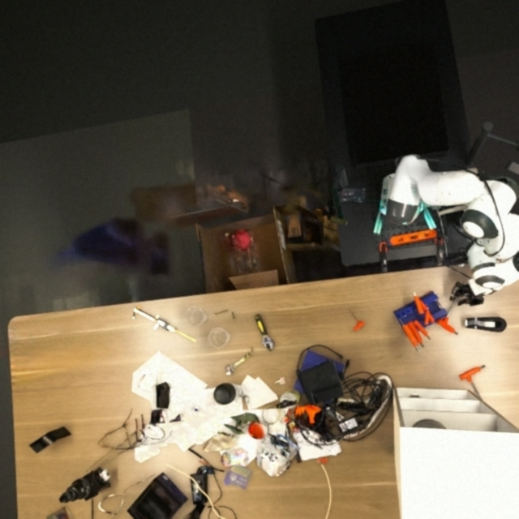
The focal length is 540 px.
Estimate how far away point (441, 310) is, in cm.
224.6
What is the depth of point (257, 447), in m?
2.43
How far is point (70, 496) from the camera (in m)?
2.30
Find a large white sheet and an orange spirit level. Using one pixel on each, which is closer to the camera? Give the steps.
Large white sheet: pixel (190, 388), depth: about 253.1 cm
Orange spirit level: pixel (404, 240), depth: about 226.2 cm
Depths: 226.2 < 253.1
Closer: orange spirit level
